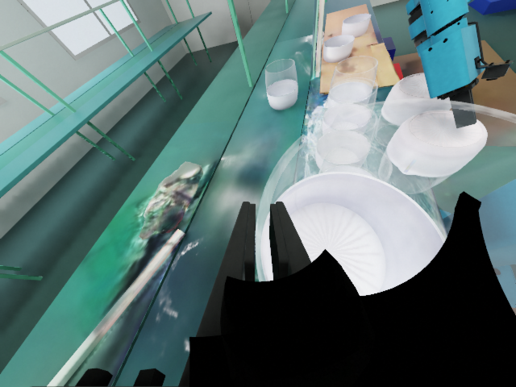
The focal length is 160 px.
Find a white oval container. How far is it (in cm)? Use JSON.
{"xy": [339, 51], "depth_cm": 91.0}
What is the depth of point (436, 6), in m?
0.273
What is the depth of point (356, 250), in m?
0.210
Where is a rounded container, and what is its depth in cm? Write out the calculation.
Pixel: (284, 72)
Opposite edges: (266, 84), (297, 84)
Size in pixels = 297 − 266 = 31 px
Actual size ≈ 15.3 cm
Depth = focal length × actual size / size in pixels = 160 × 15.3 / 31 = 79.0 cm
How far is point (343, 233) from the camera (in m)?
0.220
